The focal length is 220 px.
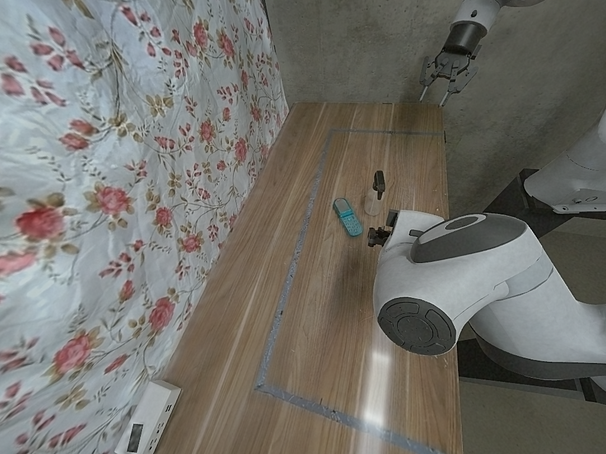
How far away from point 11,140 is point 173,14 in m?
0.44

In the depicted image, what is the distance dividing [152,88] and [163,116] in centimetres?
5.8

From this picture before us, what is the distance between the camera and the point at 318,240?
0.76m

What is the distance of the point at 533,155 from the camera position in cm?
114.0

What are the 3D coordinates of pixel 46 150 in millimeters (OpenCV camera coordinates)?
(-409, -122, 354)

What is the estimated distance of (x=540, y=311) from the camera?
203 mm

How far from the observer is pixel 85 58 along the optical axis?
1.246 feet

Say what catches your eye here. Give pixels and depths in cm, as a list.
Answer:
- white power socket box (134,437): 51.0 cm
- blue phone (351,230): 74.2 cm

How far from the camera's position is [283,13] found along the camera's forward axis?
3.040ft

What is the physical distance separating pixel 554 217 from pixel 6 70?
1317 mm

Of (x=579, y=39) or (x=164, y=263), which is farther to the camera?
(x=579, y=39)

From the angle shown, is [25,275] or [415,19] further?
[415,19]

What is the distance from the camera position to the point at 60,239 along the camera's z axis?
0.38m

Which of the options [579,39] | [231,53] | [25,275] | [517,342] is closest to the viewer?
[517,342]

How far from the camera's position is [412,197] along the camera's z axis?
2.628 feet

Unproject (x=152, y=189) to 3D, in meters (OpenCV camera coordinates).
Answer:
(-0.357, -0.089, 0.526)

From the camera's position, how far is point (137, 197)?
1.642 feet

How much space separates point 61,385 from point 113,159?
1.425 ft
